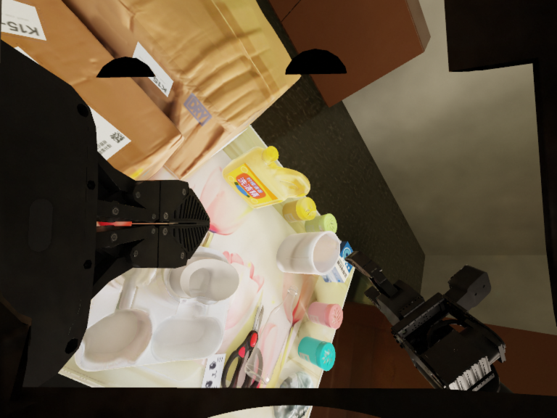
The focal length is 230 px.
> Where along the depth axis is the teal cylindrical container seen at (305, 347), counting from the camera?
roughly 601 millimeters
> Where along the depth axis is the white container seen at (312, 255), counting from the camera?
roughly 522 millimeters
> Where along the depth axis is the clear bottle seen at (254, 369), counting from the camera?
roughly 456 millimeters
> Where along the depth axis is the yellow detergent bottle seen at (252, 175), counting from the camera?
roughly 478 millimeters
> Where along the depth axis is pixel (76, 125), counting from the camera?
roughly 66 millimeters
